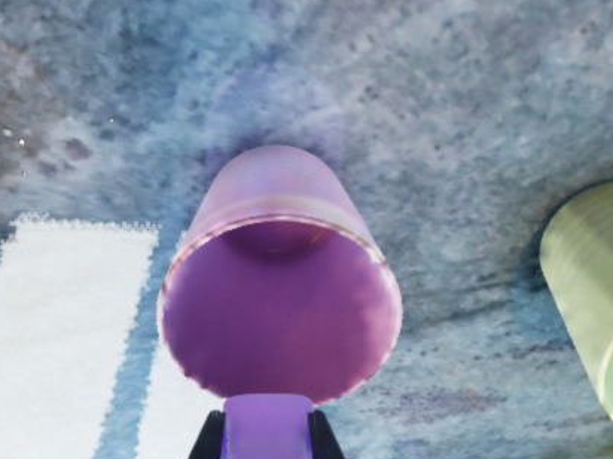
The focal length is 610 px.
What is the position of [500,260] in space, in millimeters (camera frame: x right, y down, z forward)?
(88, 15, 282)

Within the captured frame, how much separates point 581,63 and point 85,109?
19.0 cm

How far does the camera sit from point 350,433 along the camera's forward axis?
0.332 meters

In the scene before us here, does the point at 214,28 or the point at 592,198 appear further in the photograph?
the point at 592,198

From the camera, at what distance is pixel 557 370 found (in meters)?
0.317

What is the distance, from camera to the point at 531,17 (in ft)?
0.761

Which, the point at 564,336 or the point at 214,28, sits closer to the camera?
the point at 214,28

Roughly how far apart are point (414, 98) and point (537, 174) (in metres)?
0.064

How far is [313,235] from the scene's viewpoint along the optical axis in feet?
0.876

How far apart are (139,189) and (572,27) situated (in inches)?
6.99

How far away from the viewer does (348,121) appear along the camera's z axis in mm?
246

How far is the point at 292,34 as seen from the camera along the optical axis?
0.751 ft

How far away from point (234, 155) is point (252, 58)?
39mm

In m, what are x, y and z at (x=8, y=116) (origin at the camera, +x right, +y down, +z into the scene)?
(-0.118, -0.044, 0.236)

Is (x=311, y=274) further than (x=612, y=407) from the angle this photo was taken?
Yes

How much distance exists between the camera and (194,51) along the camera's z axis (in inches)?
9.03

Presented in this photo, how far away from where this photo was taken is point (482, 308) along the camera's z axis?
0.295 m

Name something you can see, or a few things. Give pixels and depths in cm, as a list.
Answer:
- pink cup (268, 244): 26.8 cm
